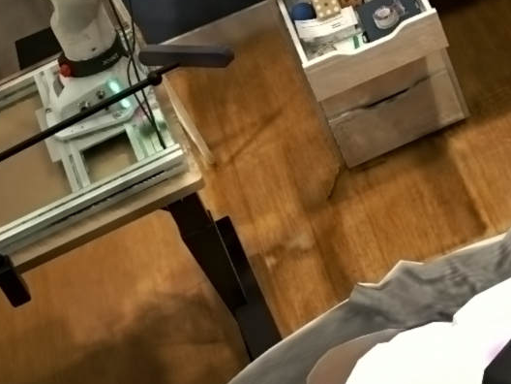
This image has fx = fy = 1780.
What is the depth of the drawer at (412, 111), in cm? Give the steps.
Real size ≈ 32.2 cm
Edges: (338, 143), (455, 93)
Size in pixels = √((455 - 338)² + (143 - 93)²) = 127 px
Distance from the camera = focal length · real size / size in pixels = 1780 · 32.2 / 127 = 451.3 cm
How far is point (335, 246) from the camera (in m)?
4.40
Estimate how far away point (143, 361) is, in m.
4.29
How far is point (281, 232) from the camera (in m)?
4.50
